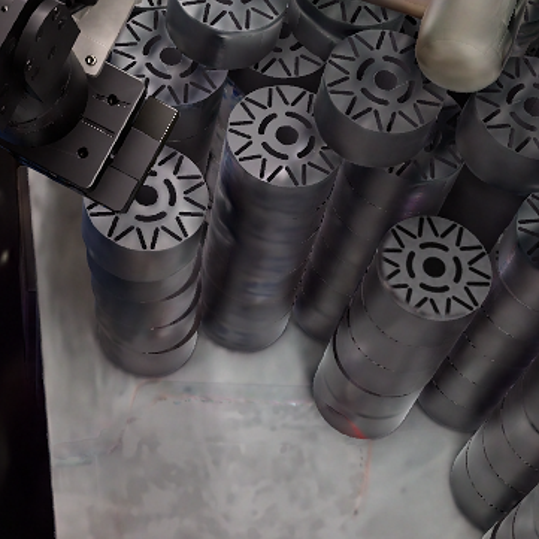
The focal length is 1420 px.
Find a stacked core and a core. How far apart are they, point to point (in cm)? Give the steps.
Stacked core: at (260, 260), depth ~ 94.7 cm
Core: at (259, 161), depth ~ 86.8 cm
Offset in the image plane ~ 6.1 cm
Depth offset = 94.7 - 86.8 = 7.9 cm
Total distance = sqrt(offset in the image plane**2 + depth offset**2) = sqrt(6.1**2 + 7.9**2) = 10.0 cm
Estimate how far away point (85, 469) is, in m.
1.025
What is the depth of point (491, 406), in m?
1.027
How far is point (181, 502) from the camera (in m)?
1.020
